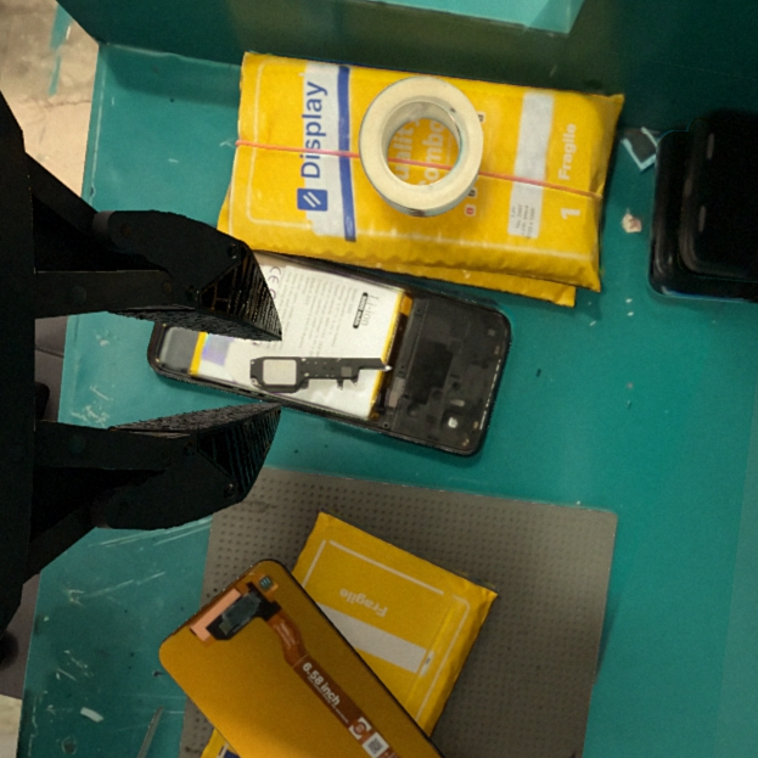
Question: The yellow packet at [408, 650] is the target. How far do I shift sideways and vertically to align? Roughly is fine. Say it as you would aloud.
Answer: Right: two inches; down: five inches

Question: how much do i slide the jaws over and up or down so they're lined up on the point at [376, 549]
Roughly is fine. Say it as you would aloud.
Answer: Right: one inch; down: three inches

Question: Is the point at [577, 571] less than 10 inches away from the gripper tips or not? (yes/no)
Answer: Yes

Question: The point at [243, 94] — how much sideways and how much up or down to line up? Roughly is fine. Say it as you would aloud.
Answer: Left: one inch; up: five inches

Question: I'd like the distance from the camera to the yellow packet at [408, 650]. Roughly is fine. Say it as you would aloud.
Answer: Nine inches

